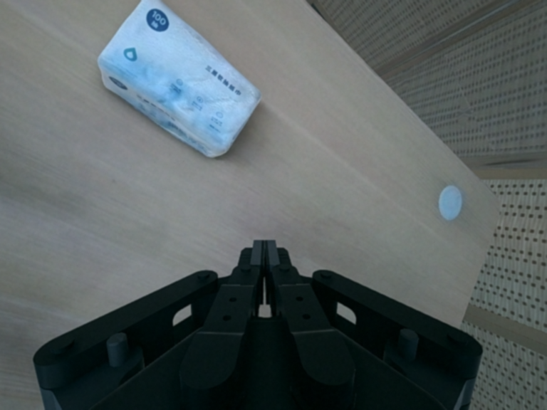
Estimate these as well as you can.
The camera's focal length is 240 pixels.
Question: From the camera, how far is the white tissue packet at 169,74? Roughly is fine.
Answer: Measured from the camera, the white tissue packet at 169,74 is 25 centimetres away.

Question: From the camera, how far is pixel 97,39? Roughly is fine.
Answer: Measured from the camera, pixel 97,39 is 28 centimetres away.

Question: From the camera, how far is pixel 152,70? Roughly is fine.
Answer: Measured from the camera, pixel 152,70 is 24 centimetres away.

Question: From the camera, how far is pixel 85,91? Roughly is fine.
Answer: Measured from the camera, pixel 85,91 is 28 centimetres away.

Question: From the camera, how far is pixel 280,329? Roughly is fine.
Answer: Measured from the camera, pixel 280,329 is 8 centimetres away.

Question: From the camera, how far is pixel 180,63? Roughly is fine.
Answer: Measured from the camera, pixel 180,63 is 25 centimetres away.

